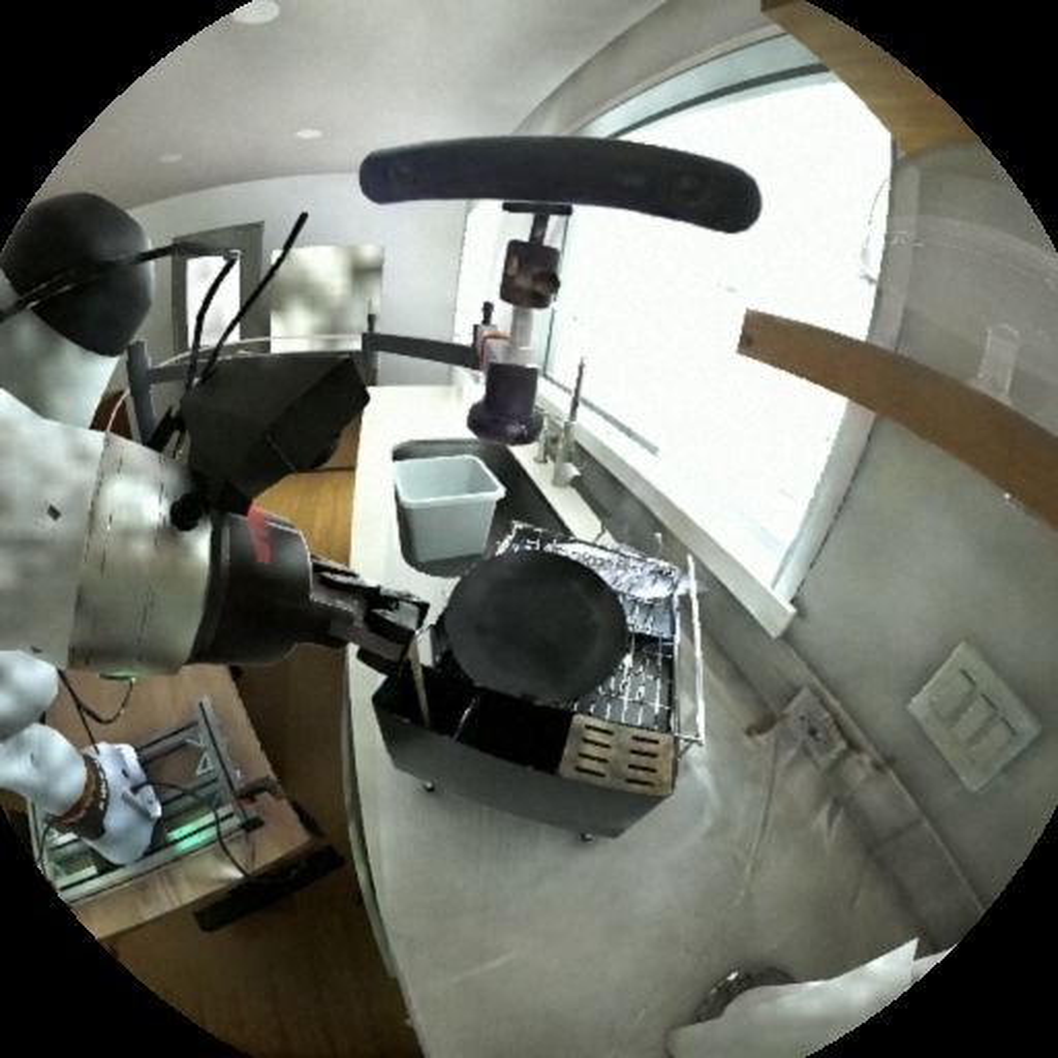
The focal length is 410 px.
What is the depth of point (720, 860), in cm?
35.3
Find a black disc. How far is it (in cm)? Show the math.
Position in the image: (501, 606)
Edges: (448, 599), (625, 650)
Apparent span = √((625 - 448)² + (650 - 599)²) = 184 px
Real span ≈ 22.7 cm
Distance from the camera = focal length × real span / apparent span = 410 × 22.7 / 184 = 50.6 cm
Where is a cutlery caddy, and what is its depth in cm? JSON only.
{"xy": [614, 773], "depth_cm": 28.9}
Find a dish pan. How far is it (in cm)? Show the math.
Position in the image: (441, 523)
Edges: (401, 512), (499, 498)
Apparent span = √((499 - 401)² + (512 - 498)²) = 99 px
Real span ≈ 26.7 cm
Distance from the camera = focal length × real span / apparent span = 410 × 26.7 / 99 = 110.6 cm
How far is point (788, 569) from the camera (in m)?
0.557
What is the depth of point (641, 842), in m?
0.382
